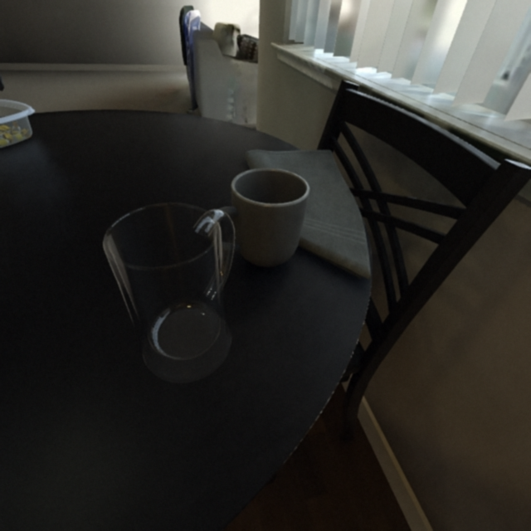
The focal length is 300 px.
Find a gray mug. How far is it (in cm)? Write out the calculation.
Position in the image: (278, 197)
Endpoints: (249, 262), (273, 168)
Size in pixels = √((273 − 249)² + (262 − 168)²) = 97 px
Physical size ≈ 12.4 cm
Depth = focal length × physical size / size in pixels = 300 × 12.4 / 97 = 38.4 cm
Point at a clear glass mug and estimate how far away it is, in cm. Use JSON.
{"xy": [185, 324], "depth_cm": 22.8}
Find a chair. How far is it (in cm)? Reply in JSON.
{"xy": [416, 139], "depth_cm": 49.9}
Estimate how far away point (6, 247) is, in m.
0.405
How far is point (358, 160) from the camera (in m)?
0.639
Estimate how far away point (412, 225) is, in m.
0.495
